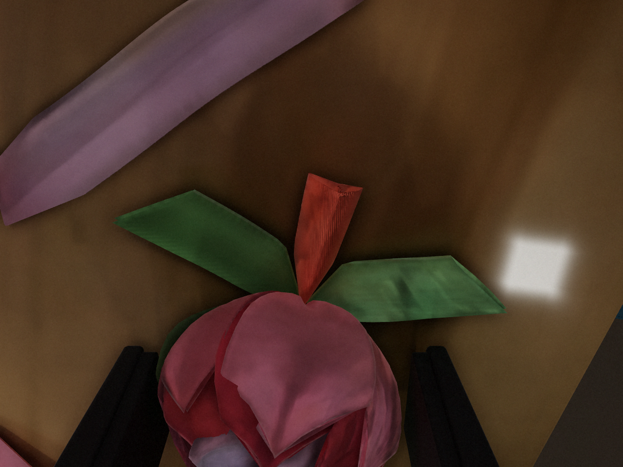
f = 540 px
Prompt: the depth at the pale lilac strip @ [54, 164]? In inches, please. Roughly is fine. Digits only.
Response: 4

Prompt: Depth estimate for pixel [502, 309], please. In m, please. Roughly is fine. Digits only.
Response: 0.10

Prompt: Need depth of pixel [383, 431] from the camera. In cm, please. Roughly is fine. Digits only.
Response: 9

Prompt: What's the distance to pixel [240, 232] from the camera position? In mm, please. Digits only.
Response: 108

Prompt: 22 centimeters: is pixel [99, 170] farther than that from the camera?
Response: nope

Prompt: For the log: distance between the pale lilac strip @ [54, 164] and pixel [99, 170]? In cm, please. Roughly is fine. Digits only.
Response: 1

